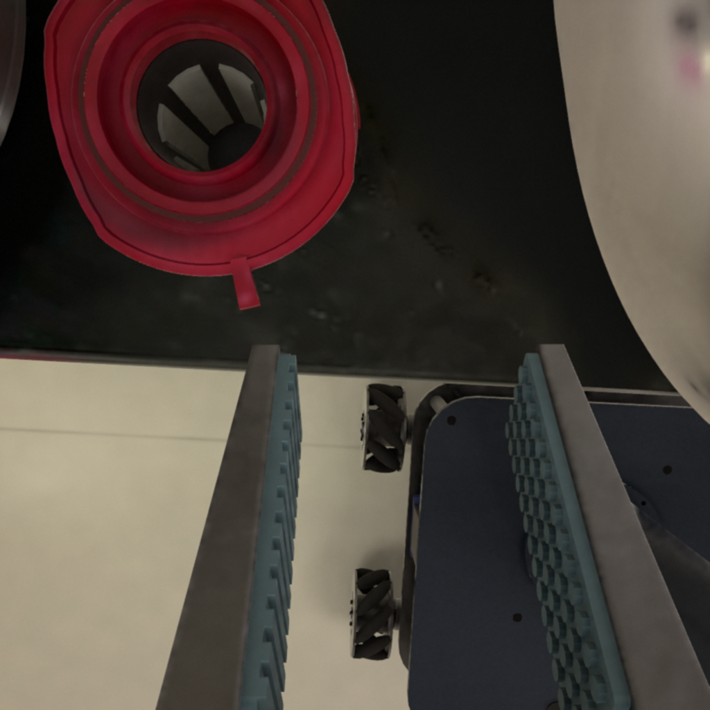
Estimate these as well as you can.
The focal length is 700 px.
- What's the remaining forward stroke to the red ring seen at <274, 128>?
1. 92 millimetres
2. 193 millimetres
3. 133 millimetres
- 1
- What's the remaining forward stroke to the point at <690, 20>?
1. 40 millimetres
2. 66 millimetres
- 2
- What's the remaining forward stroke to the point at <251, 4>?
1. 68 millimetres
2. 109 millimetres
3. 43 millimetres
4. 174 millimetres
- 2
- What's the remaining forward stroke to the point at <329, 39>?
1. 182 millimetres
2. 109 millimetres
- 2
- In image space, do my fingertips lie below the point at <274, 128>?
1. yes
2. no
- 1
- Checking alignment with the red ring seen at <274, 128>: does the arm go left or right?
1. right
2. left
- 2
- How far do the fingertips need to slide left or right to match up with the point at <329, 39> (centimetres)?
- left 1.6 centimetres
